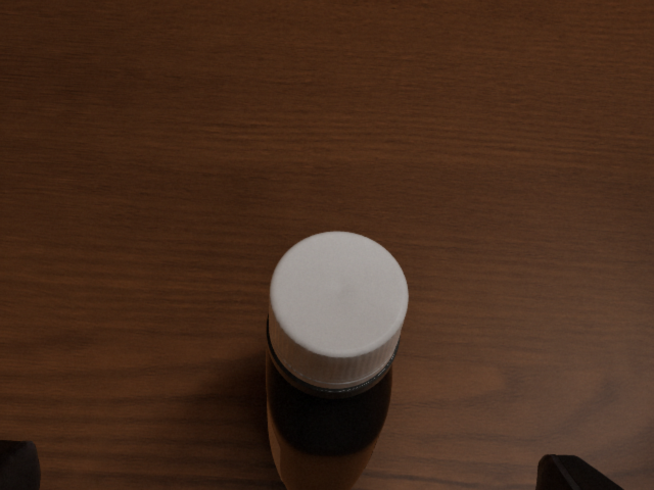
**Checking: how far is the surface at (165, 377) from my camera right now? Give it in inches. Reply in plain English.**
The surface at (165, 377) sits 10.2 inches from the camera.

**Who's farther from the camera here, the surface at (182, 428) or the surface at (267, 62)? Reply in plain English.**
From the camera's viewpoint, the farther of the surface at (182, 428) and the surface at (267, 62) is the surface at (267, 62).

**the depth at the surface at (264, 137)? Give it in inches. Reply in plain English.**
The surface at (264, 137) sits 12.2 inches from the camera.

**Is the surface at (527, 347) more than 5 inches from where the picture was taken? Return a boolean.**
true

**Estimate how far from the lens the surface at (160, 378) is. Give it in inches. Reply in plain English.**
Measured from the camera, the surface at (160, 378) is 10.2 inches away.

